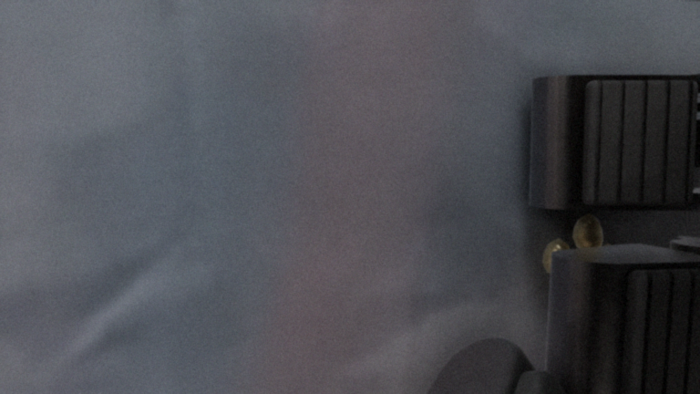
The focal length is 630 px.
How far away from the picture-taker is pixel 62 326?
0.096 m

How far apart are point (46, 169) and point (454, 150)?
68 mm

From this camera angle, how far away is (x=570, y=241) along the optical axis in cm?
12.3

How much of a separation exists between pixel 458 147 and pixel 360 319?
36 mm

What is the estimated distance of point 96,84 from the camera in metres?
0.096

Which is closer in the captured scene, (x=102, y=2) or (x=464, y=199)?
(x=102, y=2)

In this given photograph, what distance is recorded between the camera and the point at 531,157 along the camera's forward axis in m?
0.112

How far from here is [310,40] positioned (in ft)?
0.346

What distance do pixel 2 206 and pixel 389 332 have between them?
6.5 centimetres

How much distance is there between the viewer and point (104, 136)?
0.096 m

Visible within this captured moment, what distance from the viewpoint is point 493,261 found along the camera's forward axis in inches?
4.65

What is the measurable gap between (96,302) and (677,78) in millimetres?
100

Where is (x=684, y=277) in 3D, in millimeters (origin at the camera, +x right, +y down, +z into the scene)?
(48, 12, 90)

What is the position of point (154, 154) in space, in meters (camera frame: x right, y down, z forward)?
(-0.031, -0.007, 0.099)

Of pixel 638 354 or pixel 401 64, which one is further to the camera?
pixel 401 64

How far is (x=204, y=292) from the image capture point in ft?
0.334

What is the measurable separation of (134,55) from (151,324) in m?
0.042

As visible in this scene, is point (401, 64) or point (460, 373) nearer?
point (460, 373)

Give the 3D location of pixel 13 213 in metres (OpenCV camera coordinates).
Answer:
(-0.050, 0.002, 0.093)

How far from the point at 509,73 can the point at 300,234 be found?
0.162ft

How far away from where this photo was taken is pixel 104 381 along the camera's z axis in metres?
0.098
